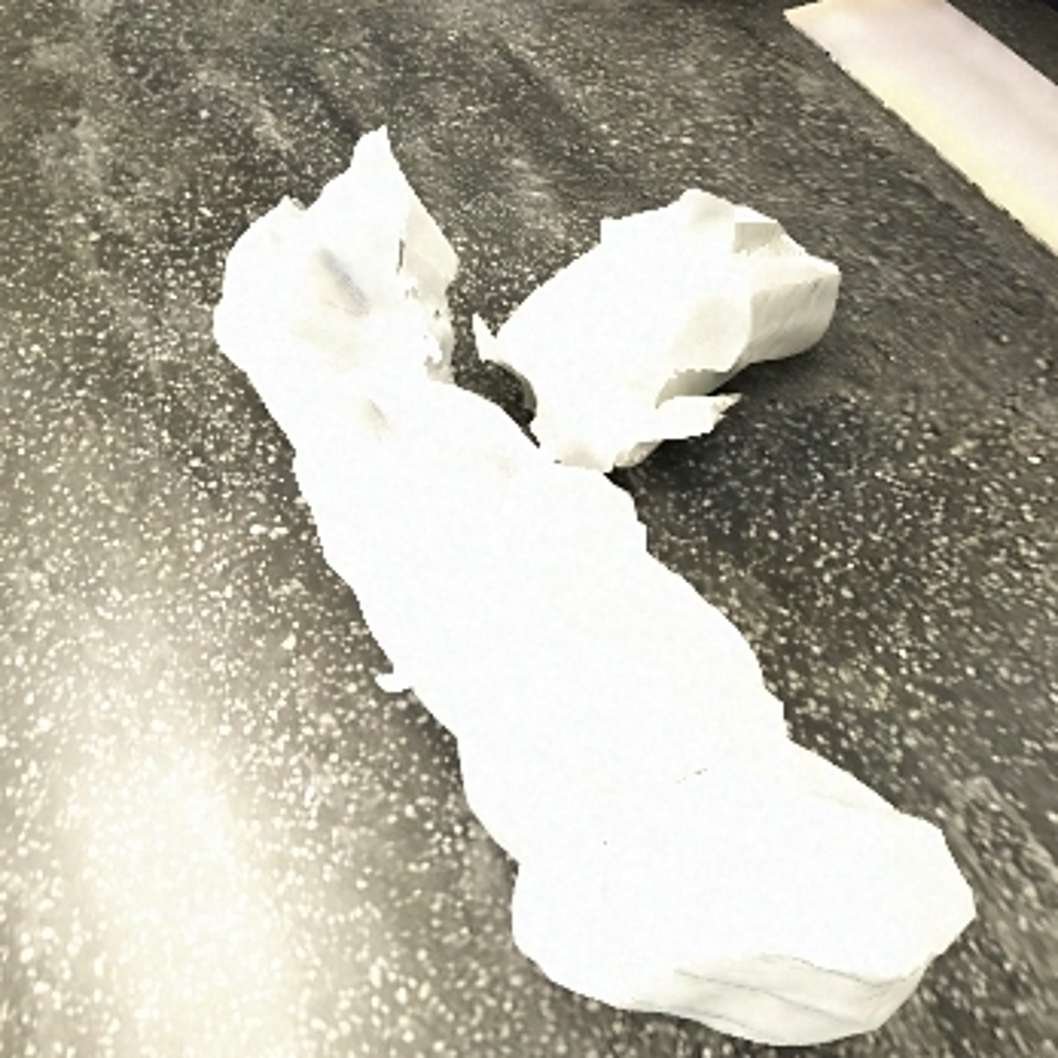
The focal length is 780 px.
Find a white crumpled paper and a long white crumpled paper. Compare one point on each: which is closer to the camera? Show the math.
White crumpled paper: at (718, 288), depth: about 21.6 cm
Long white crumpled paper: at (782, 843), depth: about 13.9 cm
Depths: 13.9 < 21.6
Answer: long white crumpled paper
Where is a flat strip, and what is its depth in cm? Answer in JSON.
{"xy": [894, 28], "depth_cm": 38.9}
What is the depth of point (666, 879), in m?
0.137
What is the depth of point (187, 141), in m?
0.333
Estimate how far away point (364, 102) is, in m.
0.350
